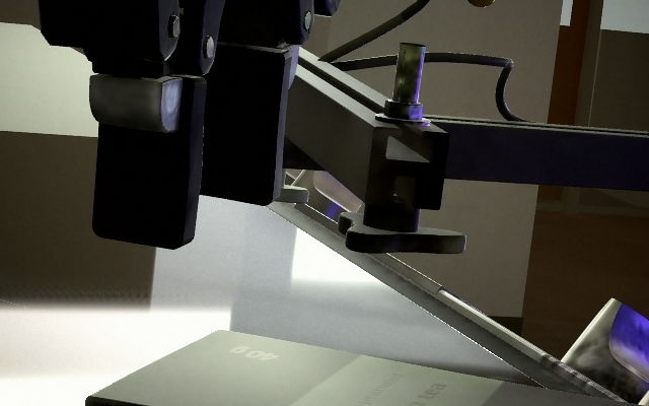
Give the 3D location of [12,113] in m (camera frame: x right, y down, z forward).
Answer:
(-0.252, -0.072, 1.543)

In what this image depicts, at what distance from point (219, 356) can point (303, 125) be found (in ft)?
0.829

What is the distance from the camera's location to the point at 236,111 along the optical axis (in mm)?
457

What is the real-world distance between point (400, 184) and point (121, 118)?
232mm

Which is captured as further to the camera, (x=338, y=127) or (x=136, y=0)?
(x=338, y=127)

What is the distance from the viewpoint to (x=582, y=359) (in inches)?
34.11

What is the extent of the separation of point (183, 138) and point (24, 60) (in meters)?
1.608

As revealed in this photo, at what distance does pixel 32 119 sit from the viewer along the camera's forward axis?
1.519 m

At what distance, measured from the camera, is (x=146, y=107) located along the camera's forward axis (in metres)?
0.392

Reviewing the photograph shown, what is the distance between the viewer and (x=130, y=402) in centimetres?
39.8

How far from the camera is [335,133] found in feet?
2.114

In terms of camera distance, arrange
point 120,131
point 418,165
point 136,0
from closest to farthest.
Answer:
point 136,0, point 120,131, point 418,165

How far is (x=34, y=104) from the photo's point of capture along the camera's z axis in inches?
63.78

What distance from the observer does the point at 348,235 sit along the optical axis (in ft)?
1.951

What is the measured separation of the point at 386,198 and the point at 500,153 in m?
0.251

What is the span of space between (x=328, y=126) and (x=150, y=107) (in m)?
0.266

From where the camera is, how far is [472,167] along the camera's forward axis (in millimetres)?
839

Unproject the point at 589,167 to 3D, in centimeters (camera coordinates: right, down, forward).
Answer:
(11.9, -1.6, 85.9)

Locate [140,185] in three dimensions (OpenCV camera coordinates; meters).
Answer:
(-0.039, -0.004, 0.409)

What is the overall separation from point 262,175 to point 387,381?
0.190 feet

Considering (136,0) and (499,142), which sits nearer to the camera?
(136,0)

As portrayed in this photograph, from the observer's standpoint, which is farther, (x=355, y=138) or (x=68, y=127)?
(x=68, y=127)

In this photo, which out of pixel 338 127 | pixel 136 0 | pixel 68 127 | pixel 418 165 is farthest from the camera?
pixel 68 127
